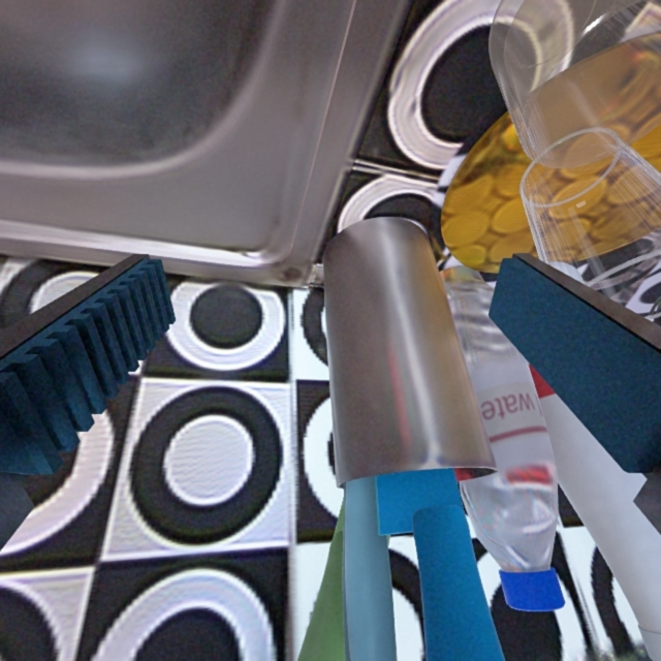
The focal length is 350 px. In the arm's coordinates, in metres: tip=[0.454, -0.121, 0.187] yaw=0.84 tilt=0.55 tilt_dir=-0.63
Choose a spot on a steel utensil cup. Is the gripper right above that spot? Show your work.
Steel utensil cup: at (383, 306)
Going straight down, the gripper lands at: (309, 38)
Error right in the image ≈ 0.035 m
Error up in the image ≈ -0.099 m
Image right, in the arm's axes = (cos(yaw), sin(yaw)) = (cos(0.84), sin(0.84)) = (0.667, 0.745)
Image up, in the arm's axes = (-sin(yaw), cos(yaw)) = (-0.745, 0.667)
Move = error right × image right + error up × image up = 0.035 × (0.667, 0.745) + (-0.099) × (-0.745, 0.667) = (0.097, -0.040) m
Goal = tip + move = (0.454, -0.121) + (0.097, -0.040) = (0.551, -0.161) m
Distance to move = √(0.097² + (-0.040)²) = 0.105 m
Lined up (within 0.02 m)? 0.105 ≥ 0.02, so no
